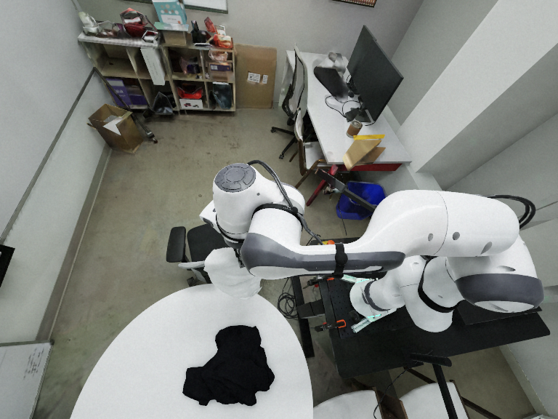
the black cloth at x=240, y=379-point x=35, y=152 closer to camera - the black cloth at x=240, y=379
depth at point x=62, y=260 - 1.49 meters
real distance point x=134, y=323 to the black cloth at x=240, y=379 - 0.52 meters
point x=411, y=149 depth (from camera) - 1.73 meters
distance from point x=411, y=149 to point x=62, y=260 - 2.91 meters
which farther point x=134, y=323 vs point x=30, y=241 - point x=30, y=241
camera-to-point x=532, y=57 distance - 1.01 meters
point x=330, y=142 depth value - 1.67 meters
